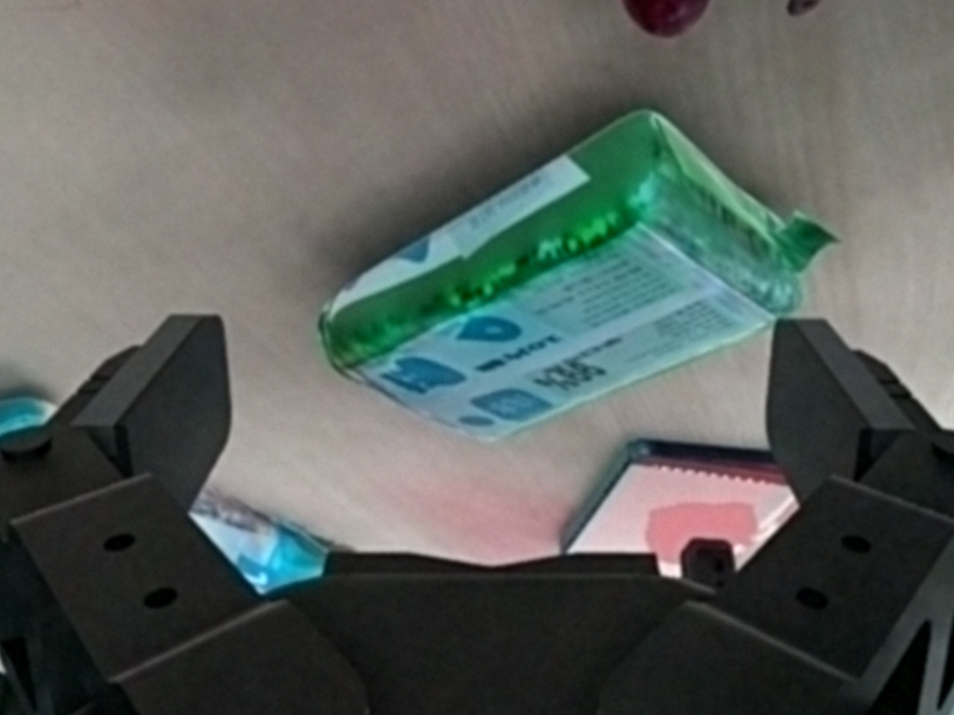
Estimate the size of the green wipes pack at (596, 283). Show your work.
True size: about 11.8 cm
Opposite edges: (396, 404), (746, 194)
Size in pixels = sqrt((746 - 396)^2 + (404 - 194)^2) = 408 px
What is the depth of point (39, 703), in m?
0.088
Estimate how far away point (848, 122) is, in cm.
23.5
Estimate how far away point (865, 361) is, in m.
0.137
